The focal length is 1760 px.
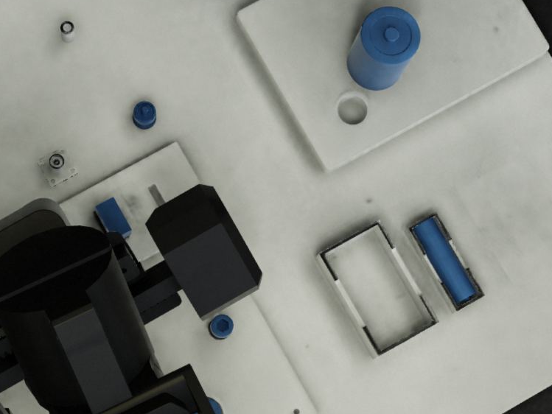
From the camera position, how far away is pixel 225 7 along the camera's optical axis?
1.02 m

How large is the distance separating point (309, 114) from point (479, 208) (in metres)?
0.11

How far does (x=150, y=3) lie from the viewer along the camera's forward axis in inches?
40.00

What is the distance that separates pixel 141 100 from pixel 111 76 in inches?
0.85

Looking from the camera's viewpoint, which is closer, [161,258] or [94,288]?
[94,288]

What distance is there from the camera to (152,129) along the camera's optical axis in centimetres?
100.3

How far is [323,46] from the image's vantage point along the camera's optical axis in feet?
3.30

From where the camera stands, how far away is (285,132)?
39.74 inches

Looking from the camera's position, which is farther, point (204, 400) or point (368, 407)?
point (368, 407)

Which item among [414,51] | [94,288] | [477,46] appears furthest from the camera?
[477,46]

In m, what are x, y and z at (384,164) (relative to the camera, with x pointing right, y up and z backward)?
(0.062, 0.024, -1.011)

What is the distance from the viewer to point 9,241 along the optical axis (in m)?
0.82

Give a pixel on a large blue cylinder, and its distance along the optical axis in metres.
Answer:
(376, 41), 0.949 metres

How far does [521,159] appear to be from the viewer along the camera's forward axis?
1019mm

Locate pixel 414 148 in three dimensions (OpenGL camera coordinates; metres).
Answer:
(0.080, 0.034, -1.015)

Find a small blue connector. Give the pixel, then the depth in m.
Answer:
(144, 121), 0.988 m

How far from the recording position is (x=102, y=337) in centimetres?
73.1

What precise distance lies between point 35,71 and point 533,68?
0.948 feet

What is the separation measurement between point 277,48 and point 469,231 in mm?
152
